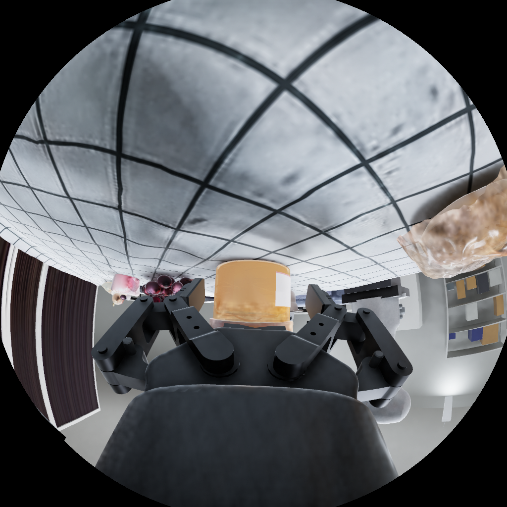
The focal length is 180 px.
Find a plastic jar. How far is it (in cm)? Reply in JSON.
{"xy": [263, 294], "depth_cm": 15.2}
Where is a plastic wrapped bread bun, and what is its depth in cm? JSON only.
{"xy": [451, 251], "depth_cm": 5.1}
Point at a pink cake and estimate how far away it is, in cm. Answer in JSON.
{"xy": [128, 283], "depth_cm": 29.8}
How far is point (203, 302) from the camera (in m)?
0.14
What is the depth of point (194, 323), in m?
0.07
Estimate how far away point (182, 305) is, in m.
0.10
